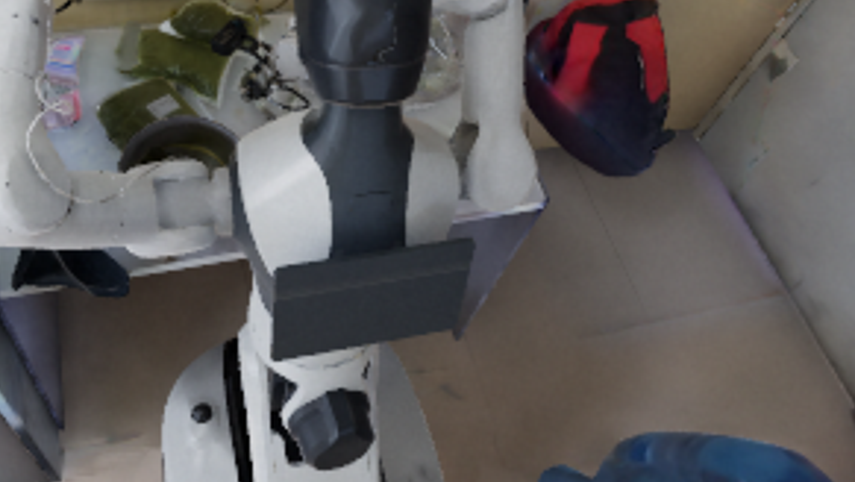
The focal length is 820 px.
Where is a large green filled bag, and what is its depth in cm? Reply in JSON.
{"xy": [163, 48], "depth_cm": 176.6}
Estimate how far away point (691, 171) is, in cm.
293.6
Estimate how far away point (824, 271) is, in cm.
253.2
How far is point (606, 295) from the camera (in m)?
2.590
